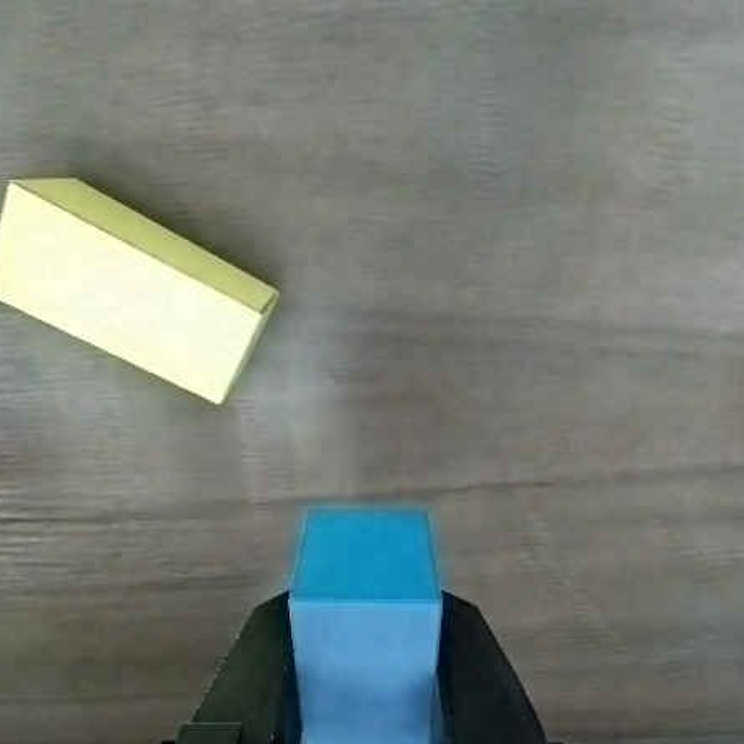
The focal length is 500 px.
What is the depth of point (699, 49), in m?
0.125
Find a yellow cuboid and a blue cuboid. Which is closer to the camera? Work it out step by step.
Yellow cuboid: at (158, 283), depth ≈ 12.0 cm
Blue cuboid: at (378, 608), depth ≈ 9.2 cm
Comparison: 9.2 < 12.0
Closer: blue cuboid
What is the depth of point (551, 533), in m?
0.191
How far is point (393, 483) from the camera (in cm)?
18.0
